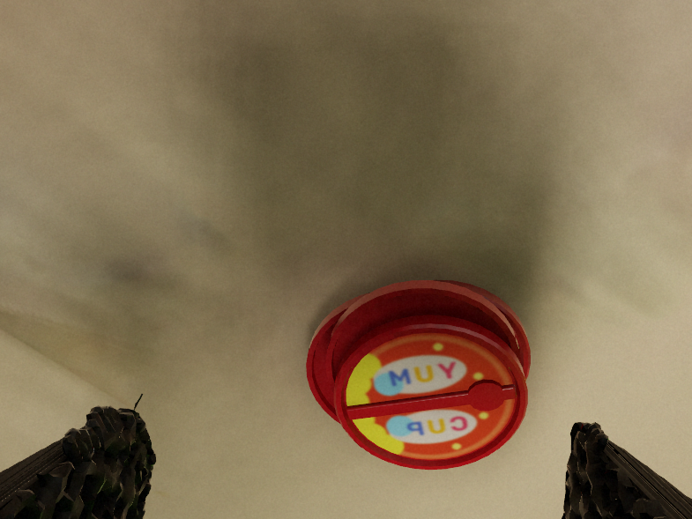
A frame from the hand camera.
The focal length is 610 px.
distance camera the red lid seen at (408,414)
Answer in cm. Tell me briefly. Maybe 16 centimetres.
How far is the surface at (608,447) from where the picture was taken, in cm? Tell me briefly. It's roughly 8 centimetres from the lens.
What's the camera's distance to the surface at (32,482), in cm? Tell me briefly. Maybe 7 centimetres.
